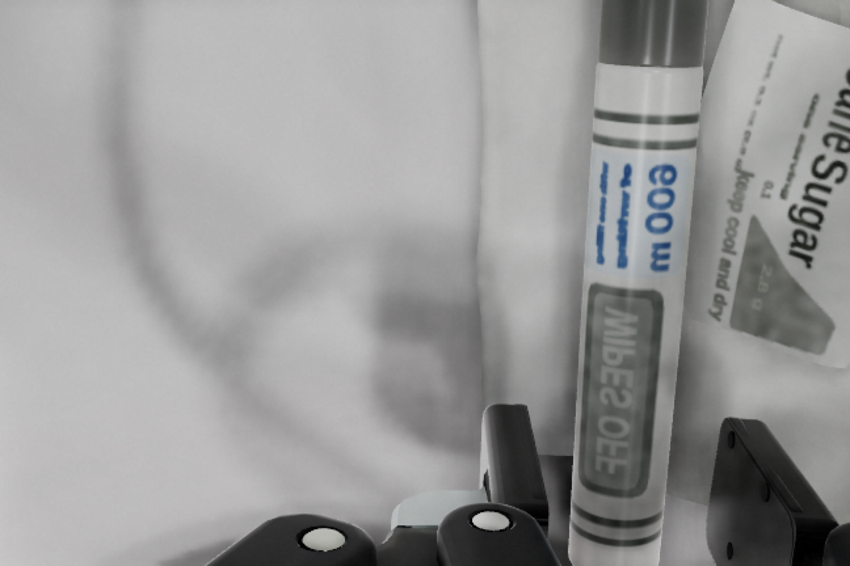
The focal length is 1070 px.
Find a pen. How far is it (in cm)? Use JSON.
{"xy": [640, 271], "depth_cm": 15.8}
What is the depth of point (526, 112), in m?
0.17
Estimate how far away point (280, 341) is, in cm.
17.8
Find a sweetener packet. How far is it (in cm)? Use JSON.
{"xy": [848, 134], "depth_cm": 15.7}
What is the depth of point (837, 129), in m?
0.16
